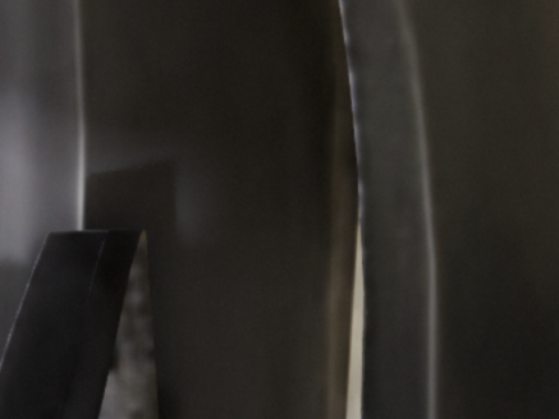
Operator: What depth would a depth sensor at the camera report for point (284, 340)?
a) 9.9 centimeters
b) 14.6 centimeters
Robot: b) 14.6 centimeters
Operator: How far into the scene is point (381, 226), counting from the camera?
a) 6.5 centimeters
b) 4.1 centimeters
c) 10.5 centimeters
d) 2.5 centimeters
Robot: c) 10.5 centimeters
Operator: What distance separates point (85, 9) from the camera?
a) 13.0 centimeters
b) 3.3 centimeters
c) 6.5 centimeters
Robot: a) 13.0 centimeters
Operator: How much farther than point (535, 284) is point (101, 21) from the camera? (Unit: cm)
Robot: 2.3 centimeters
Operator: How far off is point (88, 238) from whoever took this picture?
a) 5.2 centimeters
b) 11.2 centimeters
Robot: b) 11.2 centimeters
Operator: If I'm looking through this camera, how far away is point (408, 152)?
a) 19.7 centimeters
b) 10.3 centimeters
c) 2.8 centimeters
d) 5.4 centimeters
Robot: b) 10.3 centimeters
